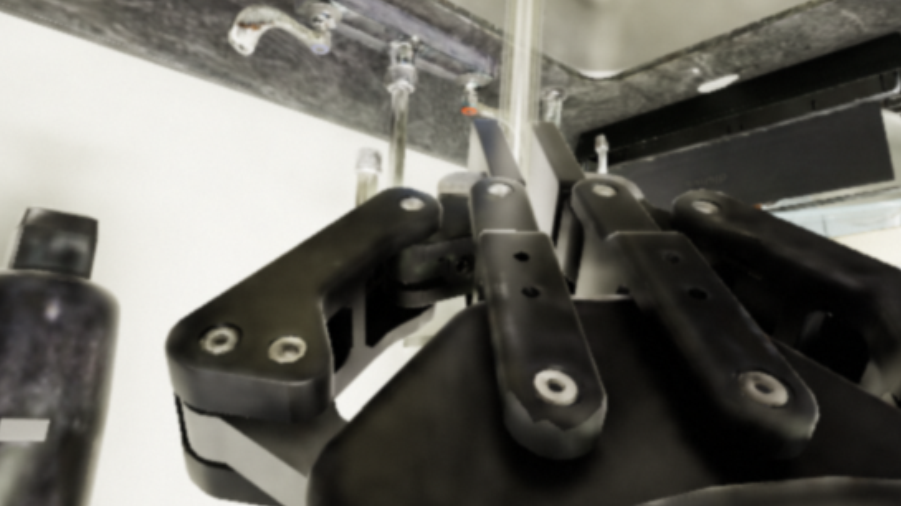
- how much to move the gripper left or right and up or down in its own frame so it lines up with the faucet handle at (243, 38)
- 15.9 cm to the left; 7.2 cm down.
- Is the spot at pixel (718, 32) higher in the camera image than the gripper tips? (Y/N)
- Y.
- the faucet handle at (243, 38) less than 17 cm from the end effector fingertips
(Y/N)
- N.
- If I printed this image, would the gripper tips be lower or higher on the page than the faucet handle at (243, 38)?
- Lower.
